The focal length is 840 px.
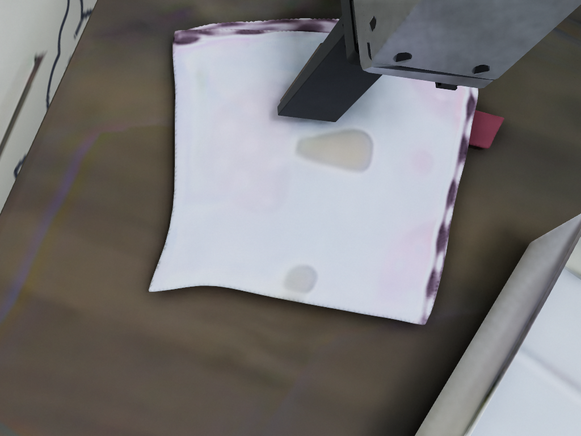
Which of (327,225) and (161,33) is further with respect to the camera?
(161,33)

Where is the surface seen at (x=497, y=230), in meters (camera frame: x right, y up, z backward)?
(0.092, -0.005, -0.373)

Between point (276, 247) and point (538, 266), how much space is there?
0.104 m

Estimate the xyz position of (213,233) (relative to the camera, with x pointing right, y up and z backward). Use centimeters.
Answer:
(-3.2, -0.6, -35.0)

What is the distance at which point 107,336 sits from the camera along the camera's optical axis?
13.86 inches

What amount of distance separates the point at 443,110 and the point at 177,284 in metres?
0.138

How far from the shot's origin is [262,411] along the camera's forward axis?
349 millimetres

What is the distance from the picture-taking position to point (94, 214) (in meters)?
0.364

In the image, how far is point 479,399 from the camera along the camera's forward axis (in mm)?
289

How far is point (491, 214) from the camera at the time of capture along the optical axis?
375 millimetres

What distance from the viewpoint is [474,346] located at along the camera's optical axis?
0.340 m

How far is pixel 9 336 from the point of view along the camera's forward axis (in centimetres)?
35.0

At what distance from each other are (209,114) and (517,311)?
152mm

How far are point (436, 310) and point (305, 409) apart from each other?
0.070 m

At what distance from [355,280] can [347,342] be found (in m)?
0.029

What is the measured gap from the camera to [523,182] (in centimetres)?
37.9

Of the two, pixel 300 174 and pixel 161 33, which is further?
pixel 161 33

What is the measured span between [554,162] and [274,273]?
140 millimetres

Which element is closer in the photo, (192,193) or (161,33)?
(192,193)

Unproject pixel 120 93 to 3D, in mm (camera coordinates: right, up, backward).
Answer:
(-76, 56, -377)

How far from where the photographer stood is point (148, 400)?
1.139 feet
